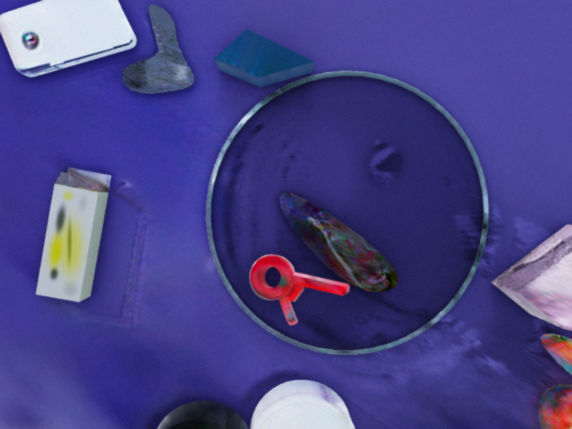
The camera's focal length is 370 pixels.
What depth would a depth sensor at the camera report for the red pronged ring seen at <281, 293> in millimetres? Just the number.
463

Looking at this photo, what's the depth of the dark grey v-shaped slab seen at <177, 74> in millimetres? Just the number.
485

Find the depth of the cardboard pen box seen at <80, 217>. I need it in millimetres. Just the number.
467

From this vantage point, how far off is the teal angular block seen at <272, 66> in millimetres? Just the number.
456

